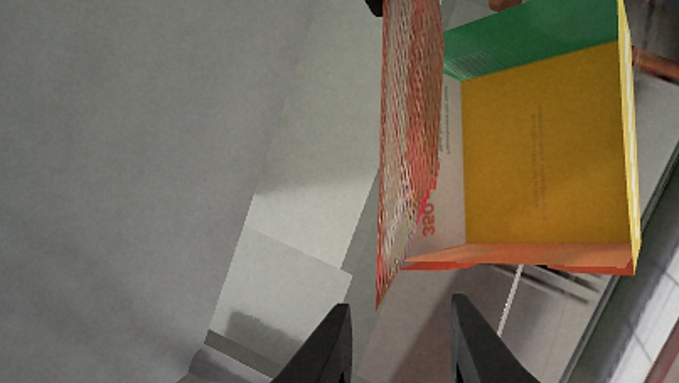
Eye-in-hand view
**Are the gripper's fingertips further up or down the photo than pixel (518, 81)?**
down

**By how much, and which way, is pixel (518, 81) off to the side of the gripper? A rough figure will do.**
right by 5cm

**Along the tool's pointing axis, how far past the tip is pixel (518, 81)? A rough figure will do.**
15cm

